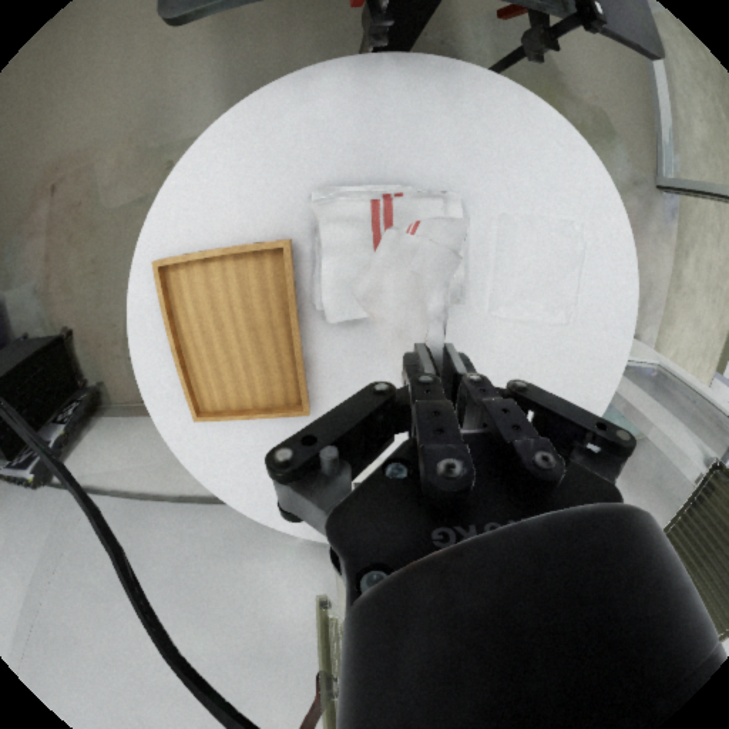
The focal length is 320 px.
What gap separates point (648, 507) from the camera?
0.642 meters

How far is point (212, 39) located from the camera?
0.630m

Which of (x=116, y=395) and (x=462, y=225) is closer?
(x=462, y=225)

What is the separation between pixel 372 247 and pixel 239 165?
0.191 meters

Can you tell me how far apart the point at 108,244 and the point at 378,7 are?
1.270 m

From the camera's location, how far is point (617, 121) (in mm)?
856

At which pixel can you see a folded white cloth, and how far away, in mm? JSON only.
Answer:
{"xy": [417, 259], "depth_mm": 186}

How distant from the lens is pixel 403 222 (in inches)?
13.37

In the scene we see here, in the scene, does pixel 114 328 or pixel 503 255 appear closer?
pixel 503 255

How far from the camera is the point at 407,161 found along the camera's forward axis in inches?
13.11

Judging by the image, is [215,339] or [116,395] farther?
[116,395]

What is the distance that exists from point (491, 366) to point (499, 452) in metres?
0.421

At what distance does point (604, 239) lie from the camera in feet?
1.303

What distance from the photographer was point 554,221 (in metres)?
0.380

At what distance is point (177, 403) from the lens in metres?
0.443

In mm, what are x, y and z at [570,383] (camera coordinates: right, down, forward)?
(385, 36, 517)

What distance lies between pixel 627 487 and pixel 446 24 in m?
1.740

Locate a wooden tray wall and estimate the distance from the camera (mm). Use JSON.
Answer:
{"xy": [214, 251], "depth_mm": 332}

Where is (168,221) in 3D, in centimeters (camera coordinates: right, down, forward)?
(-24.7, -18.1, 32.7)
